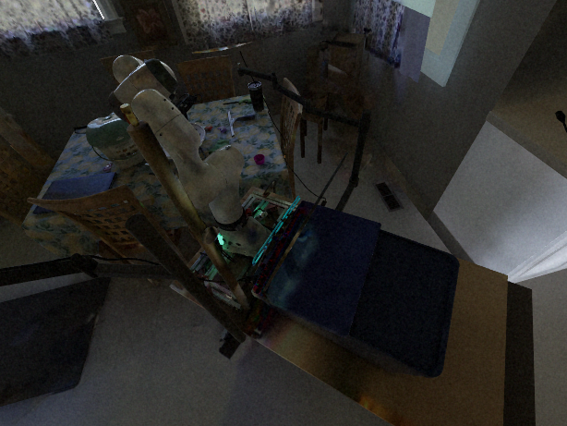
distance from camera to the black tumbler at (256, 100)?
1) 1.66 m 2) 5.33 m 3) 9.56 m 4) 2.98 m

1

Would you say the spot at (142, 58) is behind the wooden chair at (119, 196), depth-wise, from the camera's view?
1) Yes 2) No

1

Let me know the depth of the spot at (200, 174).
1) 0.76 m 2) 1.29 m

1

How much distance separates the camera from the spot at (332, 185)?
1) 1.40 m 2) 2.31 m

2

is the spot at (36, 249) behind the spot at (67, 312) depth-wise
1) Yes 2) No

1

distance camera the spot at (452, 335)
1) 1.17 m 2) 0.83 m

2

